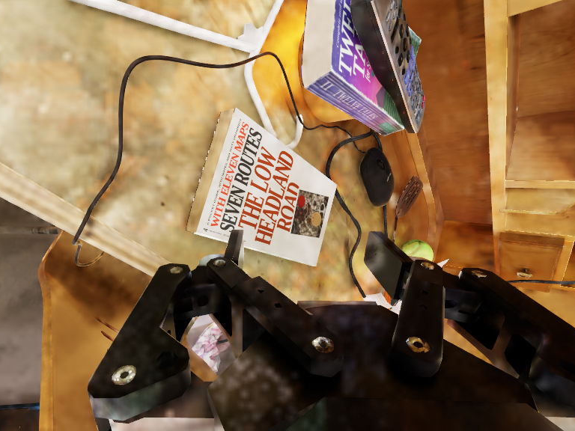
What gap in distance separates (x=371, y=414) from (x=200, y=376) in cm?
53.6

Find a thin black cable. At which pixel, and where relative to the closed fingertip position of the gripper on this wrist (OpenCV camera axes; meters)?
(93, 203), offset (-0.129, -0.022, -0.019)

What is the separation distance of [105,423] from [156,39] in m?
0.22

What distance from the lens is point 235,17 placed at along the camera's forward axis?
0.763 feet

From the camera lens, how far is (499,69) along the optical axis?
0.34 meters

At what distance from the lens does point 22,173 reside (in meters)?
0.13

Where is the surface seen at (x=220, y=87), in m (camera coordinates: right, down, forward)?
(-0.059, -0.109, 0.227)

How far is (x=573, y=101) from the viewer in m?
0.47

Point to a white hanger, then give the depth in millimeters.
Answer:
[256, 40], 247 millimeters

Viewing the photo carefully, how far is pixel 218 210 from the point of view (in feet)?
0.70

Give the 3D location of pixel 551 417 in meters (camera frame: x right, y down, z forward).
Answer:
(0.064, 0.050, 0.076)

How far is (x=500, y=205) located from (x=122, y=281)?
0.70 metres

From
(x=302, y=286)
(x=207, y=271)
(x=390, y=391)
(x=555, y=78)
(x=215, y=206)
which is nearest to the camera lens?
(x=390, y=391)

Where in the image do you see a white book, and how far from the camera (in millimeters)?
(273, 180), 260 millimeters

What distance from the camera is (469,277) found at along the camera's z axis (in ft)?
0.39

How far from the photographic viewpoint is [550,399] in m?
0.08

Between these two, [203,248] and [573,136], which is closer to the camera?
[203,248]

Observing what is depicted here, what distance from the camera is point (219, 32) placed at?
0.726 feet

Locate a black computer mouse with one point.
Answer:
(376, 182)

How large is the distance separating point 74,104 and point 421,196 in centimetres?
72.3

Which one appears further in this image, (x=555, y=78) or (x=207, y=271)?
(x=555, y=78)
